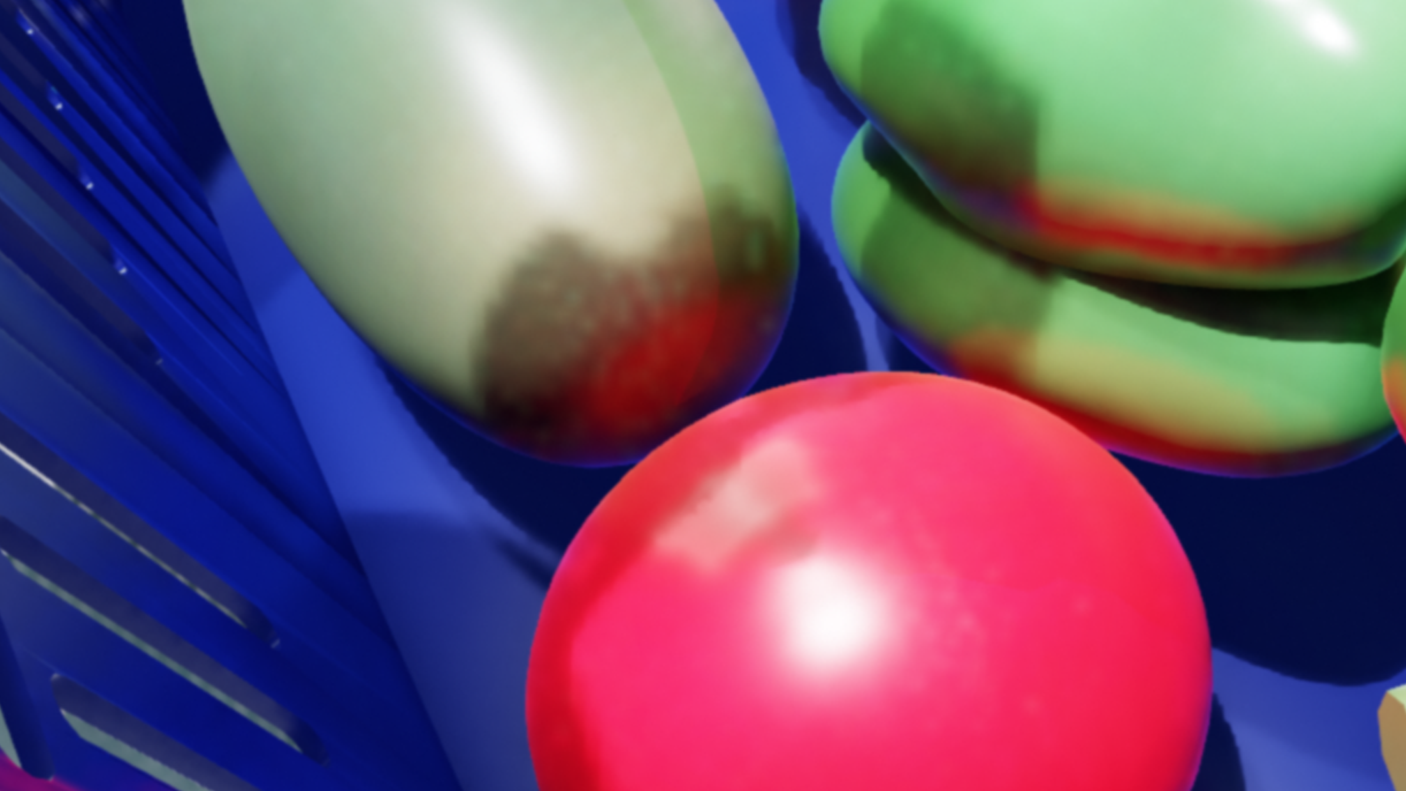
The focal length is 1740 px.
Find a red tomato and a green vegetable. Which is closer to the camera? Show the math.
Red tomato: pixel (883, 714), depth ≈ 14.7 cm
Green vegetable: pixel (527, 160), depth ≈ 18.3 cm
Depths: 14.7 < 18.3
Answer: red tomato
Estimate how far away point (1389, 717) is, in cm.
12.7
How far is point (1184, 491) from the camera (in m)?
0.21
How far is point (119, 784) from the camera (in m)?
0.12
